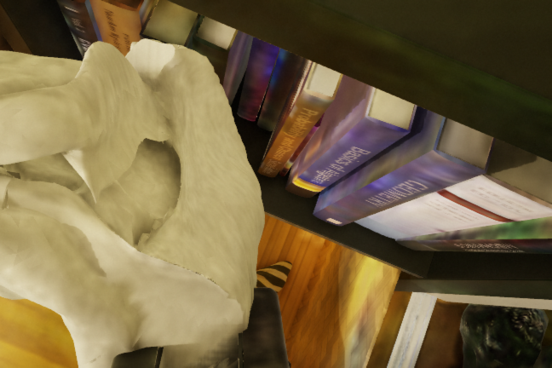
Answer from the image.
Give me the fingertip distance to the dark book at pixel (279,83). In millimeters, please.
331
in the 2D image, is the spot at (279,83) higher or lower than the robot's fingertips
higher
